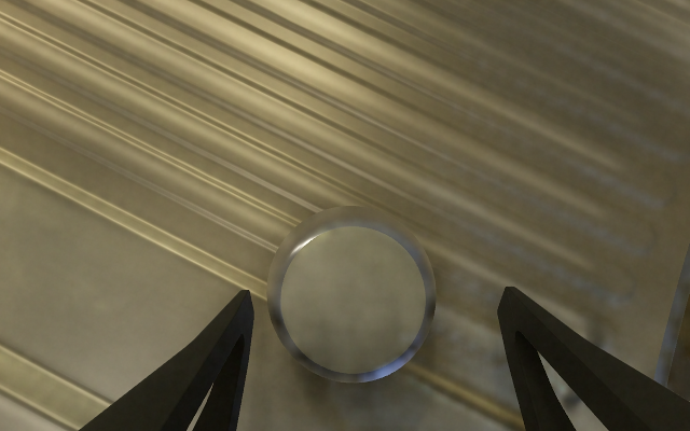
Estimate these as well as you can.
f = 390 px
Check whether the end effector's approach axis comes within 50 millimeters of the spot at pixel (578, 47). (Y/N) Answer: N
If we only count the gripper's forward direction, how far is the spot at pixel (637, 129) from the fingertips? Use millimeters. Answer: 67 millimeters
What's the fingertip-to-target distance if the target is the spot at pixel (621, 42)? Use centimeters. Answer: 16.4 centimeters
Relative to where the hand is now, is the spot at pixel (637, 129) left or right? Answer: right
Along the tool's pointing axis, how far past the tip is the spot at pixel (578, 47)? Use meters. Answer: 0.092 meters
